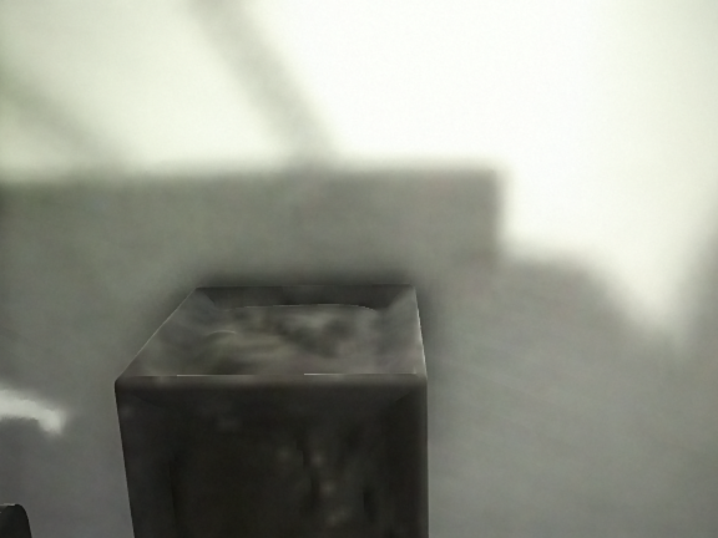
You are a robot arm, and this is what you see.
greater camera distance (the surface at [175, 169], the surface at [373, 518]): surface at [175, 169]
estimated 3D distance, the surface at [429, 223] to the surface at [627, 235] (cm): 4.7
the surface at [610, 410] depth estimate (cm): 17.8
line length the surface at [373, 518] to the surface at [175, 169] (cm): 9.0
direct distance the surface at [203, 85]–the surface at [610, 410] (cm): 12.7
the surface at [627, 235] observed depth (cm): 16.6
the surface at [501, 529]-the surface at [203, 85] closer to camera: surface at [203, 85]
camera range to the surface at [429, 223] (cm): 16.7
